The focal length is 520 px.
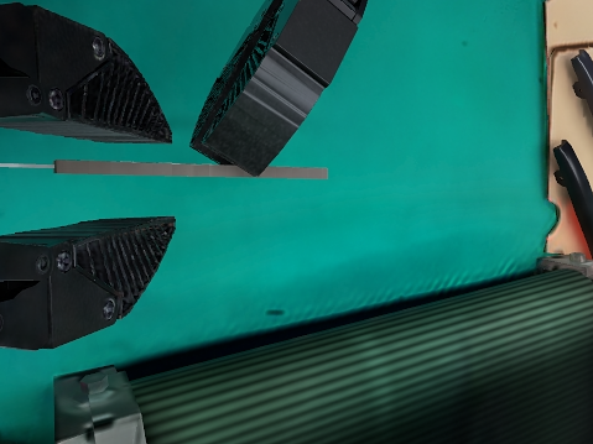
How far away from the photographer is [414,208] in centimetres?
46.9

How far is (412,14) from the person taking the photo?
44.2cm

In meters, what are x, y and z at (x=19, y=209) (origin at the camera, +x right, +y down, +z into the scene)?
(-0.170, -0.008, 0.335)

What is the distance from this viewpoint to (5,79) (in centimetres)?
11.1

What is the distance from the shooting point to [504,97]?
0.50 meters

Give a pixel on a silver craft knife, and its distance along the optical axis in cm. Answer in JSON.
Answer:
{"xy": [167, 171], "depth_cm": 20.7}

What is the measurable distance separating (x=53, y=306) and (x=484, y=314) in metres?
0.37

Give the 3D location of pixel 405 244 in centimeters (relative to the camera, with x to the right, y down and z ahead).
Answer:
(9.9, 2.0, 47.0)

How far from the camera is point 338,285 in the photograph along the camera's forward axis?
44.4 cm

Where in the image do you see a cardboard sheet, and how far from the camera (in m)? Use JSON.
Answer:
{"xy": [576, 8], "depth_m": 0.525}

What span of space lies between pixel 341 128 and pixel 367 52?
6.6cm

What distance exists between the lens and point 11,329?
0.11 metres

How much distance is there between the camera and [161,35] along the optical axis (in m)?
0.36

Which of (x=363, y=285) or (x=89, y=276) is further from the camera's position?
(x=363, y=285)

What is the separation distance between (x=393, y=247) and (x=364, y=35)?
7.21 inches

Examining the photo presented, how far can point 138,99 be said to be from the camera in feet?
0.55

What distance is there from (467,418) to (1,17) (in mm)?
411

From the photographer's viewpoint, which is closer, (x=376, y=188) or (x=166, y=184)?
(x=166, y=184)

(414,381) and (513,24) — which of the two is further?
(513,24)
